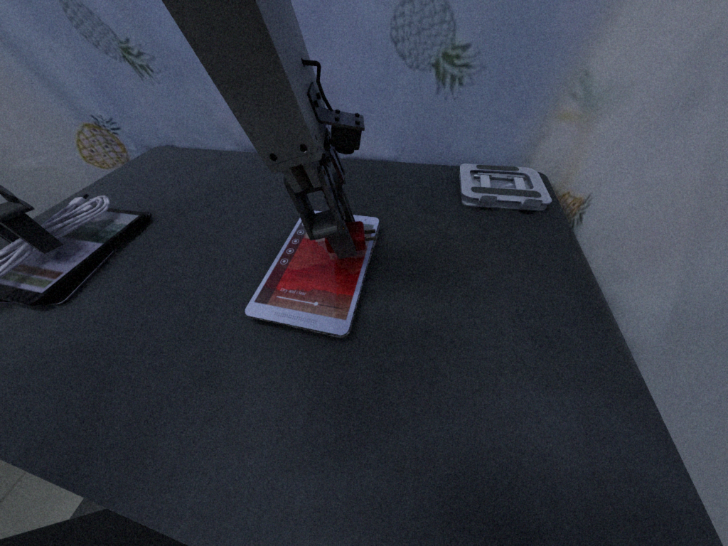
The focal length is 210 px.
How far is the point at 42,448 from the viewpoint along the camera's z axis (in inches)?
8.19

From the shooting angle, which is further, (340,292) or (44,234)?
(44,234)

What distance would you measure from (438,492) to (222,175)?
0.642 meters

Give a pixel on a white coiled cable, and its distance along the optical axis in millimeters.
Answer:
(74, 204), 364 millimeters

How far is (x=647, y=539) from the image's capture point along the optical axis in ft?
0.514

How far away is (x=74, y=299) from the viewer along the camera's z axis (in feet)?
1.019

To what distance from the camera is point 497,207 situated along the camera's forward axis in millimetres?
376

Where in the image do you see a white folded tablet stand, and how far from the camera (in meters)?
[500,188], 0.383 meters

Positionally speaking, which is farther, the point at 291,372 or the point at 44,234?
the point at 44,234

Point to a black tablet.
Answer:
[64,299]

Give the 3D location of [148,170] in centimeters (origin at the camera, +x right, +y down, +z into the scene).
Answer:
(-53.2, -25.3, 53.0)

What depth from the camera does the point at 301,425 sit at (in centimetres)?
20.8

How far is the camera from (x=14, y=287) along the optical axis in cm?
30.3

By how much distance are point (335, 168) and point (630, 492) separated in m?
0.377

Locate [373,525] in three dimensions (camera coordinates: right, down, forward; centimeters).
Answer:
(0.7, 19.7, 16.8)

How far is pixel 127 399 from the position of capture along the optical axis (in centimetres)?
22.9

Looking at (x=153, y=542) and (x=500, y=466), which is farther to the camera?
(x=153, y=542)

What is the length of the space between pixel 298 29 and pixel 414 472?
0.361 meters

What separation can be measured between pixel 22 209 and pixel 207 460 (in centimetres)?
38.9

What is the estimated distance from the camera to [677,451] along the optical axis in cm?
18.3

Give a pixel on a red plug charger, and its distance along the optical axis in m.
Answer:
(359,235), 0.259 m
